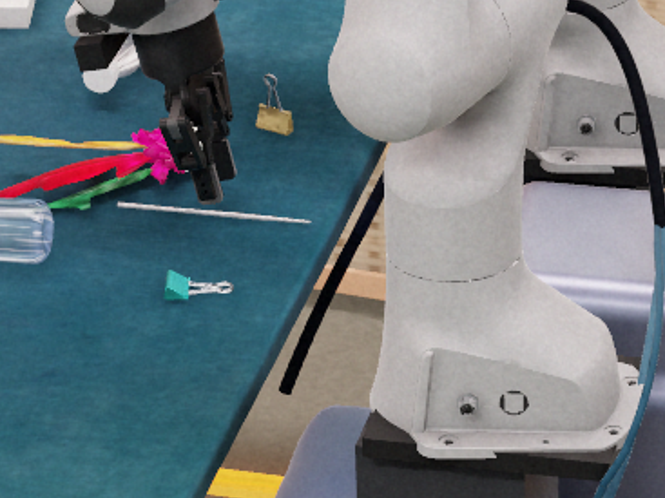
distance camera the teal binder clip at (174, 281)
(in metres) Return JSON.

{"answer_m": 3.83}

What distance separates pixel (504, 355) from the camera, in metres? Return JSON.

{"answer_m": 3.55}

camera to the colourful feather shuttlecock at (127, 163) distance pls
(in metres) Return JSON.

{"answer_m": 4.00}

Let me know the depth of the pale yellow binder clip at (276, 120). (in metres) Return JSON.

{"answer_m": 4.09}

Guess how far pixel (517, 33) is from the lens. (in metres) Return JSON.

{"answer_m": 3.47}

Report the depth value at pixel (611, 256). (in metres) Return JSON.

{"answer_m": 3.81}

For this image, determine the depth of pixel (359, 153). (in metres) Return JSON.

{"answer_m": 4.06}

Please report the distance between the lens and pixel (401, 210). (in metres) Return JSON.

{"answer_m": 3.52}

